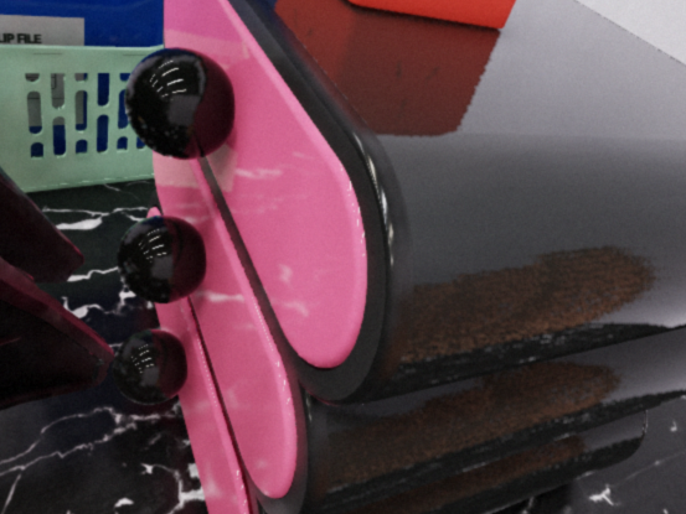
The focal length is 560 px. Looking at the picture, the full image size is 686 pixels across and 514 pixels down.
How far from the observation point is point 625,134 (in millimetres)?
147

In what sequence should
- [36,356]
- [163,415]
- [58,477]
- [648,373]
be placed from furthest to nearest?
[163,415], [58,477], [648,373], [36,356]

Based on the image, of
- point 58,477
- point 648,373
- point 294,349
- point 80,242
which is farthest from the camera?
point 80,242

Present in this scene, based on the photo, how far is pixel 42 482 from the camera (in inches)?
8.69

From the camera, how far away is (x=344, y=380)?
0.12 metres

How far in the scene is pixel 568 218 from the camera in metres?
0.12

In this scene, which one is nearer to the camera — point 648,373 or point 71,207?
point 648,373

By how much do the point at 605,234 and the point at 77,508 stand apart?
0.693 feet

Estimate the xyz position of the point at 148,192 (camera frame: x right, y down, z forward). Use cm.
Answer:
(-12.8, -4.2, 37.1)

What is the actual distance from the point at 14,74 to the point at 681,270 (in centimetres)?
31.2

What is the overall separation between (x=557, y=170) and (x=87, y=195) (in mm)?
309

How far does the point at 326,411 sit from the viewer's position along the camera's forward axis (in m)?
0.14

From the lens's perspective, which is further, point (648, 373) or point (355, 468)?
point (648, 373)

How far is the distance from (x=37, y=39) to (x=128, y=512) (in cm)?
25.1

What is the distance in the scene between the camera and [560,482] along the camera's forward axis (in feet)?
0.80

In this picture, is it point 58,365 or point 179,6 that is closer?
point 58,365

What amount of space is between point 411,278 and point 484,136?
41 mm

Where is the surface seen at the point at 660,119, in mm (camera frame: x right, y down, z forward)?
(94, -41, 165)

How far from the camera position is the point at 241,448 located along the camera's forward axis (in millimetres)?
176

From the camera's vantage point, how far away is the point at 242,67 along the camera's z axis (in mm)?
151

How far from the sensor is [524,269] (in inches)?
4.45

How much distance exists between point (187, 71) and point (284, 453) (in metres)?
0.10

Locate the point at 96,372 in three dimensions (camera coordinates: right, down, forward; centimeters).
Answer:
(-7.7, 3.6, 17.6)
